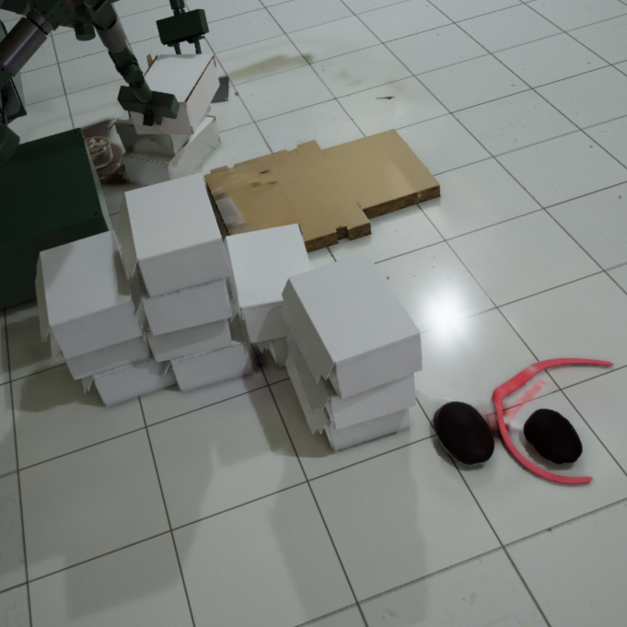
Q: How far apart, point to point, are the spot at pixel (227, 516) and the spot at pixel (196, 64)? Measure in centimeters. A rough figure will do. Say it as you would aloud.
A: one hundred forty-four centimetres
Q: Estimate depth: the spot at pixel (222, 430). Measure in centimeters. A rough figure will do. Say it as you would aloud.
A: one hundred ninety-seven centimetres
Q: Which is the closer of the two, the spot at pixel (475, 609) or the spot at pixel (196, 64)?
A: the spot at pixel (475, 609)
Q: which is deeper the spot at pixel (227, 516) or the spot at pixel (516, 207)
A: the spot at pixel (516, 207)
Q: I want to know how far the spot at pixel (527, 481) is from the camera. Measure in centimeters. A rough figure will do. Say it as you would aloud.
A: one hundred seventy-six centimetres
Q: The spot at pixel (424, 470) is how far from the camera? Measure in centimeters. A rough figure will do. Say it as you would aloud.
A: one hundred eighty-two centimetres
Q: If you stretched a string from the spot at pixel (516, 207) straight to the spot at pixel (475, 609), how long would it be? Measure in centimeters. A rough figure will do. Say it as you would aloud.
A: one hundred twenty-four centimetres
